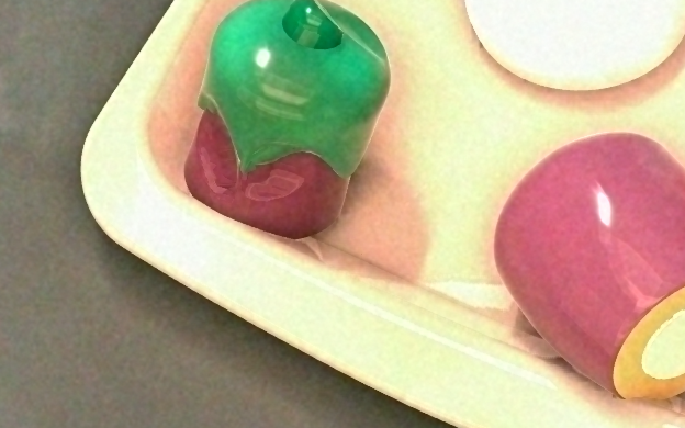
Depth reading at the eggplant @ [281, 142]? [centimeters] 61.4 centimeters
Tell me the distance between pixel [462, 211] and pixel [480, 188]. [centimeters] 0.5 centimeters
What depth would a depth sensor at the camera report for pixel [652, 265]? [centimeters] 59.1 centimeters
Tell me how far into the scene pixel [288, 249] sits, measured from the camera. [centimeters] 62.3 centimeters
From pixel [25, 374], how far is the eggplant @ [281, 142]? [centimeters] 5.8 centimeters
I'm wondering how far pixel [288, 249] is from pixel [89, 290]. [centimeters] 3.6 centimeters
